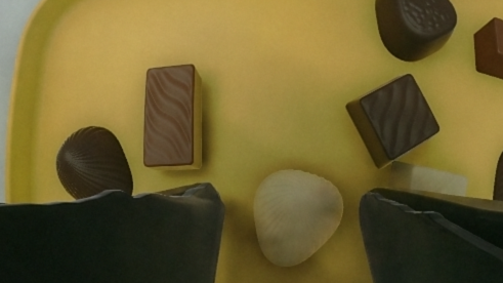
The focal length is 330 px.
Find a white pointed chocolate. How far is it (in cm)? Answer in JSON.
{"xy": [317, 203], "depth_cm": 10.4}
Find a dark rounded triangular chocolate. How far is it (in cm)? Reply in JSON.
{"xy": [422, 11], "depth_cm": 10.6}
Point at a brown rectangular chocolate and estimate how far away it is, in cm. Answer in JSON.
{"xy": [498, 51], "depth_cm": 10.6}
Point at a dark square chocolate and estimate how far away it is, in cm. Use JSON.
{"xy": [400, 118], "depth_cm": 10.7}
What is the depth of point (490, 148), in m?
0.120
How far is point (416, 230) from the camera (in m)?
0.061
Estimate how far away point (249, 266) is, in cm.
11.7
